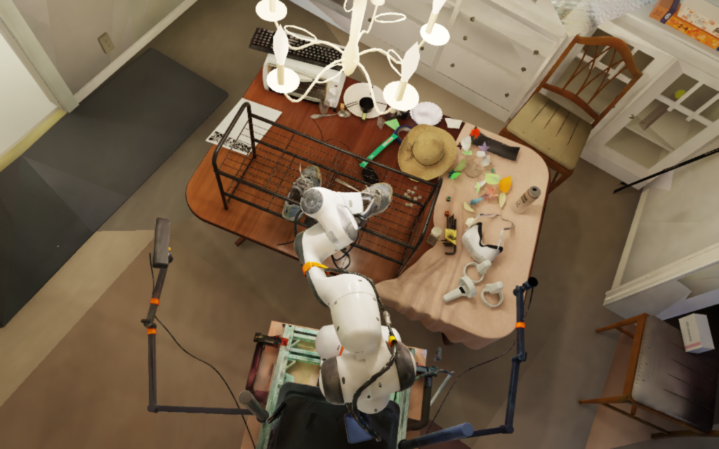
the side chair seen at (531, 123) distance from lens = 2.79 meters.
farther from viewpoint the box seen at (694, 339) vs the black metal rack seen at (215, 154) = The box.
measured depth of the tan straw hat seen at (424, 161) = 2.09 meters.
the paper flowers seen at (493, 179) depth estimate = 2.08 meters.
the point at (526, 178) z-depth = 2.24 meters.
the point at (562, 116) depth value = 2.85 meters.
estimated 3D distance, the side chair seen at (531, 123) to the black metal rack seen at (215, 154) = 2.00 meters.
